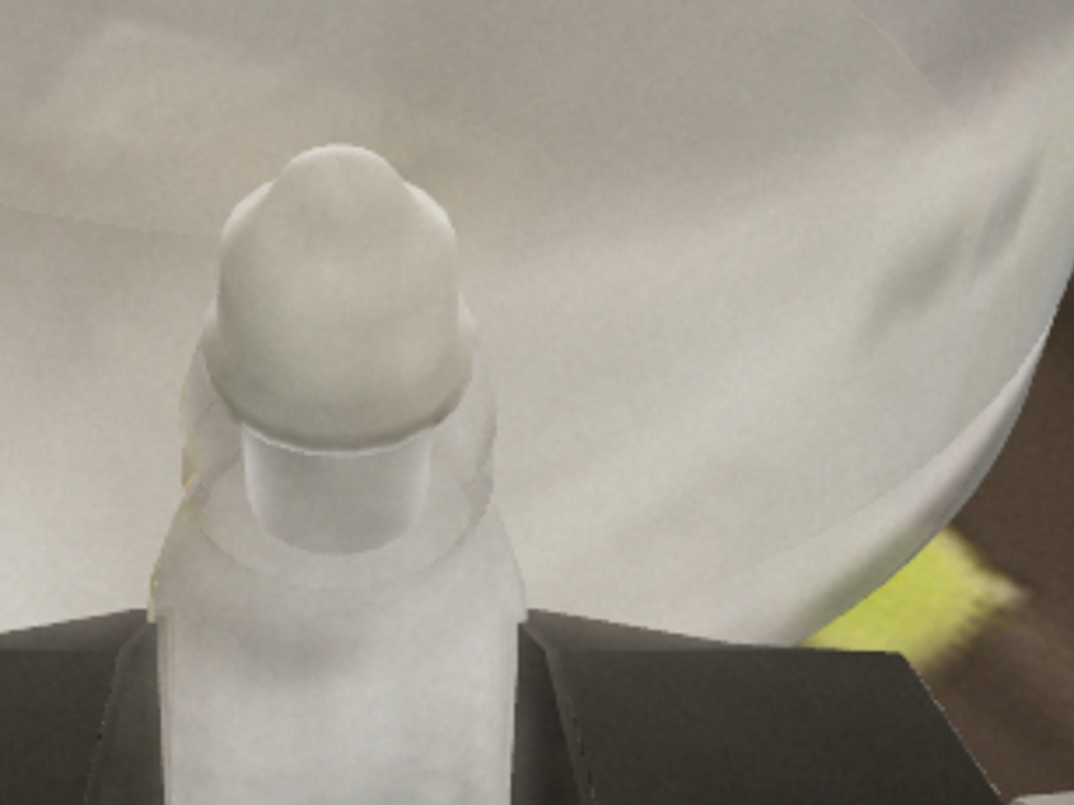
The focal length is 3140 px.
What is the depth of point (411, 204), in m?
0.12
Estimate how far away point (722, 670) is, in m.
0.11
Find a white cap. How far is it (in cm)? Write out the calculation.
Position in the image: (369, 278)
Edge pixels: (339, 147), (339, 455)
Size in pixels = 455 - 147 = 308 px
Real size ~ 1.1 cm
Depth = focal length * real size / size in pixels = 3140 * 1.1 / 308 = 11.2 cm
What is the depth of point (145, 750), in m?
0.12
